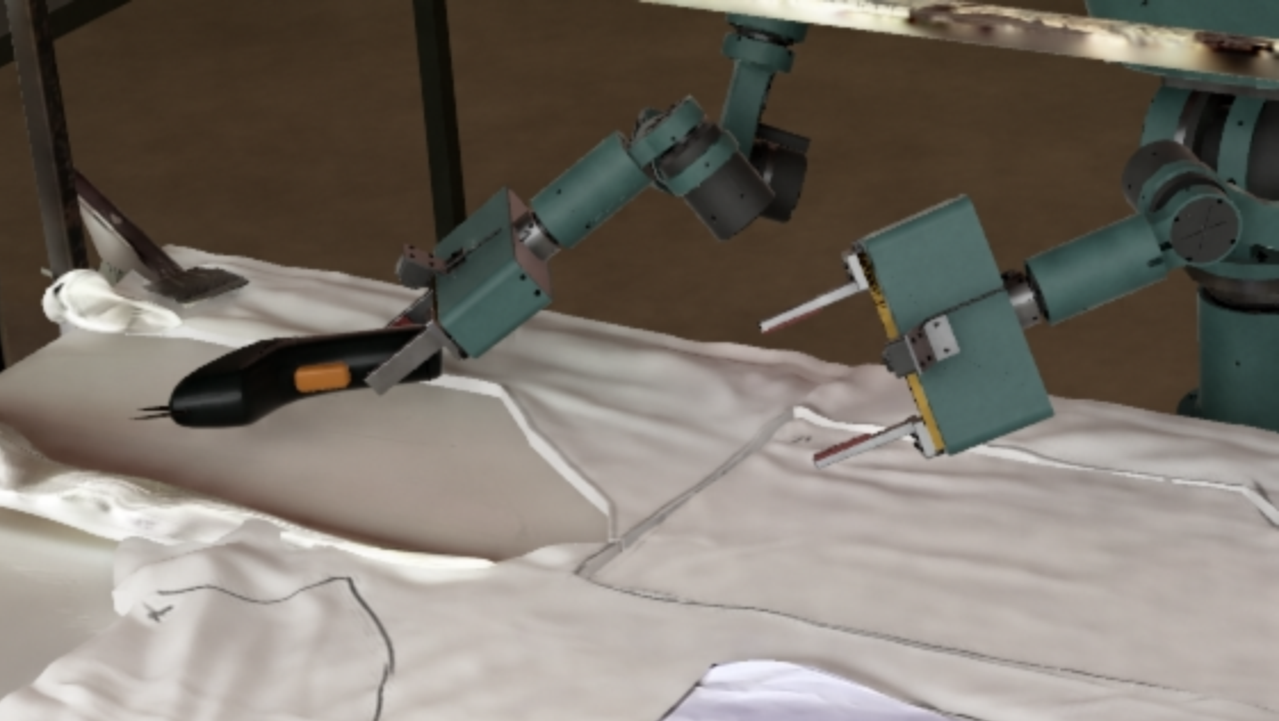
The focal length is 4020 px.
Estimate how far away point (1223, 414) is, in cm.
312.2
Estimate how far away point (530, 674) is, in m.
2.61
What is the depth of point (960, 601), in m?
2.66
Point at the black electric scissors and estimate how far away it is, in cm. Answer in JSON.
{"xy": [315, 370], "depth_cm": 296.3}
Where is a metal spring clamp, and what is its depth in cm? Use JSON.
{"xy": [119, 254], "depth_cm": 330.6}
